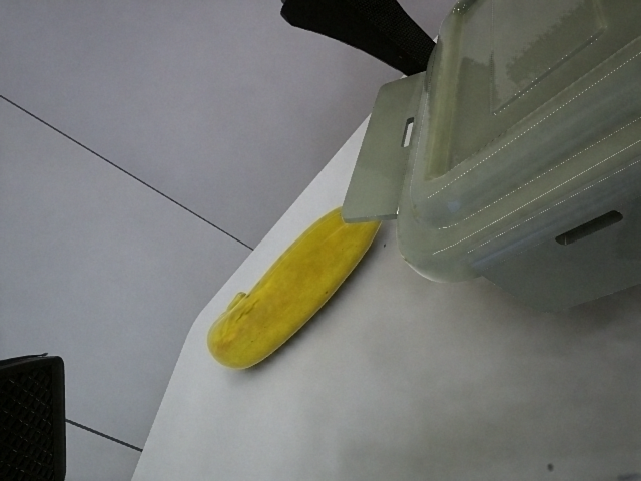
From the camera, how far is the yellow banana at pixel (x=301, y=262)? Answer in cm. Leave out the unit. 26
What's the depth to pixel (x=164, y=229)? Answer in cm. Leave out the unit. 71
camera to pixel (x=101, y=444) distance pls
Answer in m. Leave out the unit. 0.44
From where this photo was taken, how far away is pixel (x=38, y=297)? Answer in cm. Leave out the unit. 50
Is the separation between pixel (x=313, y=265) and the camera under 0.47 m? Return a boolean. True
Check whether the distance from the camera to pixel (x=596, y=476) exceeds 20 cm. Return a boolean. False
